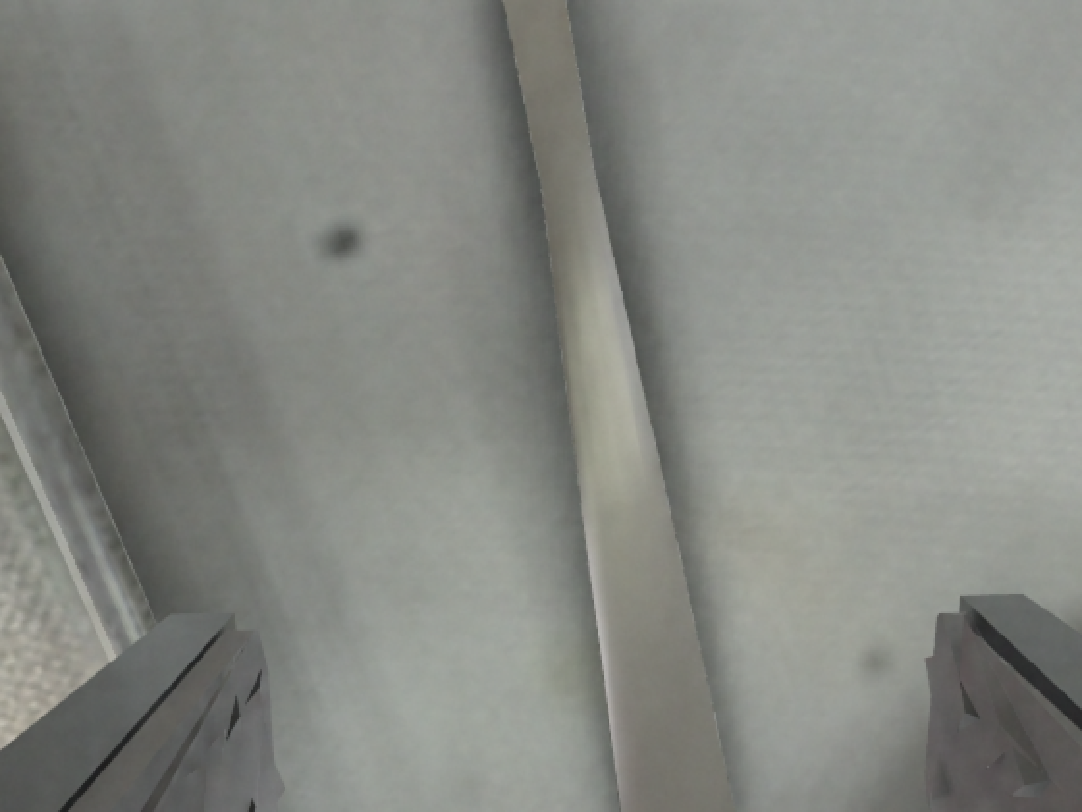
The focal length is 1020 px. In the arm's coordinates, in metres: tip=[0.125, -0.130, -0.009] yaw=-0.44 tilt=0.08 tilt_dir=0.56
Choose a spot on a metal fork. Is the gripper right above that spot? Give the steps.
Metal fork: pixel (662, 758)
Where the gripper would land: (567, 521)
Offset right in the image ≈ 0.012 m
Offset up in the image ≈ -0.032 m
Image right, in the arm's axes = (cos(yaw), sin(yaw)) = (cos(-0.44), sin(-0.44)) = (0.905, -0.426)
Image up, in the arm's axes = (-sin(yaw), cos(yaw)) = (0.426, 0.905)
Move = offset right · image right + offset up · image up = 0.012 · (0.905, -0.426) + (-0.032) · (0.426, 0.905) = (-0.003, -0.034) m
Goal = tip + move = (0.125, -0.130) + (-0.003, -0.034) = (0.122, -0.164) m
Length of the move = √((-0.003)² + (-0.034)²) = 0.034 m
Lined up (within 0.02 m)? 0.034 ≥ 0.02, so no
